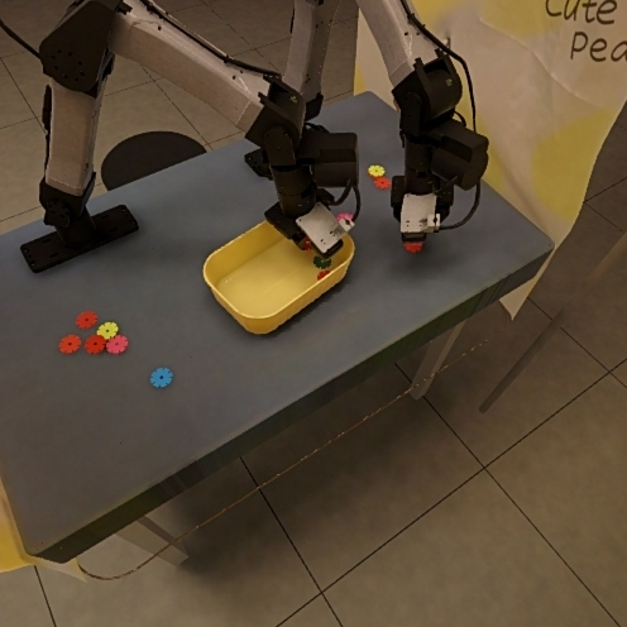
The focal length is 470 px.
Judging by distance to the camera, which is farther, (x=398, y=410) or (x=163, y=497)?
(x=398, y=410)

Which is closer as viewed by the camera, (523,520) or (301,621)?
(301,621)

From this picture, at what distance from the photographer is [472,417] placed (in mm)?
1511

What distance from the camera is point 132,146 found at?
147.5cm

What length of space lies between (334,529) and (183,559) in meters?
0.415

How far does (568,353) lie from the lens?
1.661 m

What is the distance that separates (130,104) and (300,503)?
207.7 centimetres

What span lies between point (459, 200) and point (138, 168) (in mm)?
943

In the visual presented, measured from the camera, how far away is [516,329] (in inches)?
67.35

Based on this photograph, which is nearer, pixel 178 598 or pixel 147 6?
pixel 147 6

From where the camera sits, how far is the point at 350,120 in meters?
1.117

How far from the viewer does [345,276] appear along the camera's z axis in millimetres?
857

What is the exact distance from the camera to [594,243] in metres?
1.964

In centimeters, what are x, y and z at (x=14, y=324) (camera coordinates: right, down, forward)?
(-49.0, 1.9, 77.6)

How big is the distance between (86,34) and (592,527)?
5.263ft

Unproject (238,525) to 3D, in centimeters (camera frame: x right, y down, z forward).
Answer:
(-21.0, 59.6, 130.2)

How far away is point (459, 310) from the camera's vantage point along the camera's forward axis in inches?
33.67
